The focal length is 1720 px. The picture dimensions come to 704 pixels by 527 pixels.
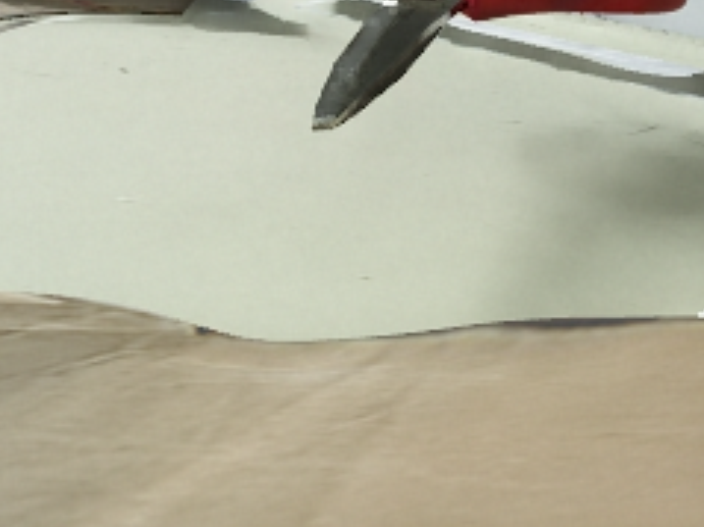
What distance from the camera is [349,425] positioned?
0.294 metres

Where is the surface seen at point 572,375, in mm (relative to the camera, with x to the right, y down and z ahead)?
(40, 20, 309)

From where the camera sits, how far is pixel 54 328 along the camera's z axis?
1.131 ft

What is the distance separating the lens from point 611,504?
25.1cm

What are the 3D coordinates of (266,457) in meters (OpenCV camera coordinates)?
(-0.014, 0.031, 0.282)

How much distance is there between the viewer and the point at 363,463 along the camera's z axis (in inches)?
10.89

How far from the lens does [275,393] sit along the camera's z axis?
0.315 meters

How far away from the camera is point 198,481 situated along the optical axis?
0.902ft

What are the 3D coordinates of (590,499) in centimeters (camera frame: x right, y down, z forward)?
(3.5, 3.4, 25.4)

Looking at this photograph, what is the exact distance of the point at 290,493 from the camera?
0.877 feet

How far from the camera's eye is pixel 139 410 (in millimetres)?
306

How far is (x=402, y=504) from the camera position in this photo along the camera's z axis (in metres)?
0.260
